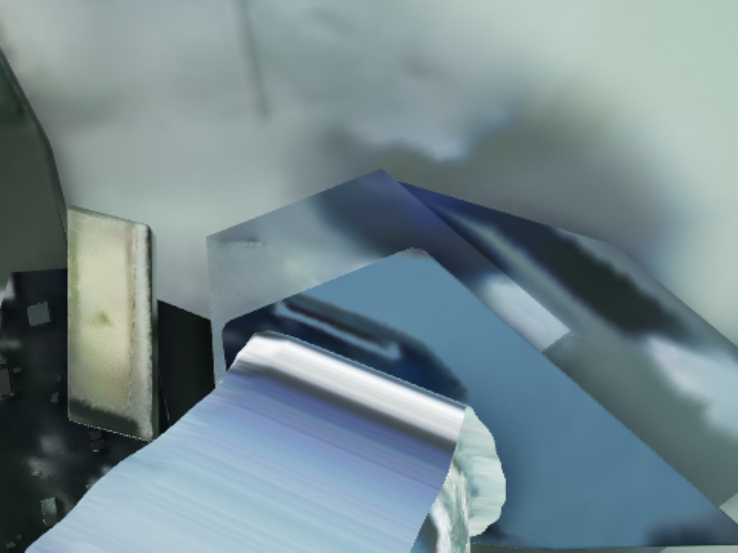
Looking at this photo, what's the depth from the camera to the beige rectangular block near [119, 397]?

Around 24.4 centimetres

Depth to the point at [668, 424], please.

Around 27.8 centimetres

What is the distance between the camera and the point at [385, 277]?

Around 24.9 centimetres

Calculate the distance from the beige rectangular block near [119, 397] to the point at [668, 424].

Around 18.9 centimetres

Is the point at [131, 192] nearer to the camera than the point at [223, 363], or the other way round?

The point at [223, 363]

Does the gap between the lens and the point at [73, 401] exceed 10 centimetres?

Yep

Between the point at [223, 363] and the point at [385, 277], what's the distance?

Around 5.9 centimetres

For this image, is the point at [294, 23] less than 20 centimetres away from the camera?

Nope

